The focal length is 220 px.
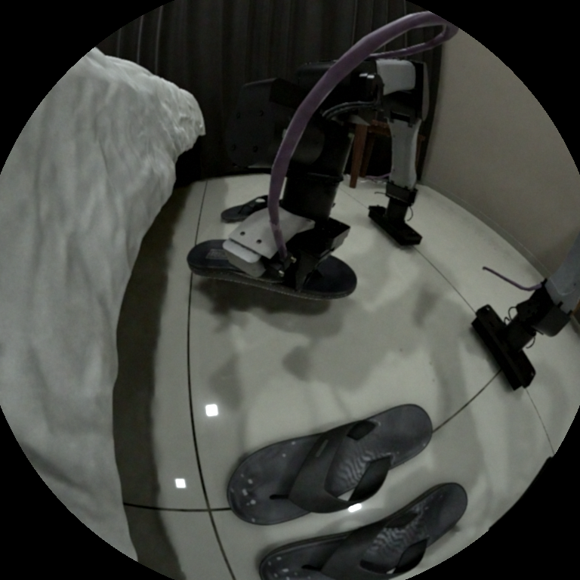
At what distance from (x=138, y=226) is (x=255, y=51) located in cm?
116.1

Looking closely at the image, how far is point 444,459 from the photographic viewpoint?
6.98 inches

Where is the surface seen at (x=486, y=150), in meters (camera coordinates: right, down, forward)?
(1.218, -0.863, 0.721)

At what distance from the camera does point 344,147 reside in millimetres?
169

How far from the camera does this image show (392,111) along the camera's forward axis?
27.7 cm

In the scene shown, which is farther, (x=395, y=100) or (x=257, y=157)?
(x=395, y=100)

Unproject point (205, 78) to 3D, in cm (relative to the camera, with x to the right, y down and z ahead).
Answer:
(-40.7, -101.1, 61.4)

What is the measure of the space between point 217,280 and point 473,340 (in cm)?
54.7

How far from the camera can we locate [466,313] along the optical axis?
1.243ft

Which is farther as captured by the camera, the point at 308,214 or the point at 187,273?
the point at 187,273

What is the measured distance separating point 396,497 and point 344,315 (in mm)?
304

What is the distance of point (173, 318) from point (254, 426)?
23.1 centimetres

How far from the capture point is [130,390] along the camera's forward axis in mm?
235

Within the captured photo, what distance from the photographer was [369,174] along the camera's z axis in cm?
125.4

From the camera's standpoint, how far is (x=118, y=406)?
0.696ft

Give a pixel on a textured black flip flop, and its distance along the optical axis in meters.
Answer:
[296,471], 0.179 meters

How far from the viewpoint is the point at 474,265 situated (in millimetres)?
533

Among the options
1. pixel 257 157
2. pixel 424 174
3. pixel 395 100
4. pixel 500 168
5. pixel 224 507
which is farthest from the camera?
pixel 424 174
